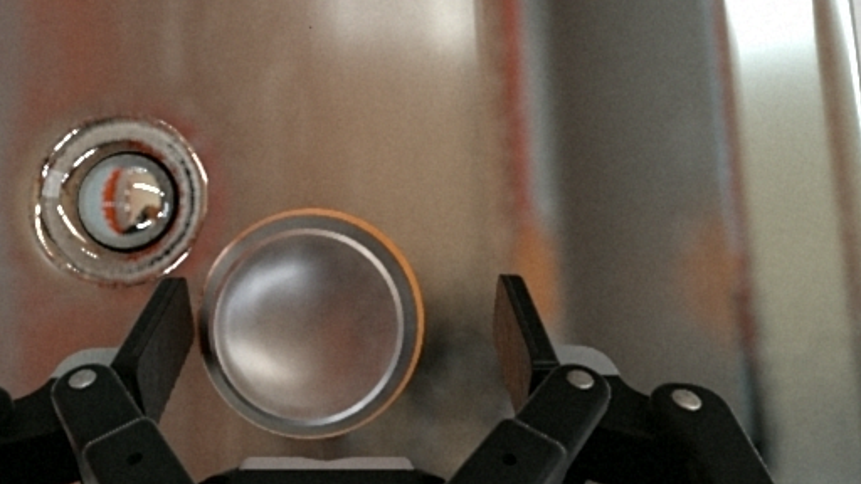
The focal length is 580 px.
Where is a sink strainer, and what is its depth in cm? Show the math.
Pixel: (143, 195)
Edges: (128, 151), (128, 253)
Size in the image = 253 - 151 = 102 px
Real size ≈ 4.5 cm
Distance = focal length · real size / size in the image = 580 · 4.5 / 102 = 25.6 cm
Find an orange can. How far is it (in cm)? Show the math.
Pixel: (279, 311)
Edges: (310, 208), (310, 438)
Size in the image = 438 - 208 = 230 px
Real size ≈ 5.3 cm
Distance = focal length · real size / size in the image = 580 · 5.3 / 230 = 13.4 cm
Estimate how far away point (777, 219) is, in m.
0.127
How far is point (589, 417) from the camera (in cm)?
10.8
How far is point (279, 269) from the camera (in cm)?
14.0
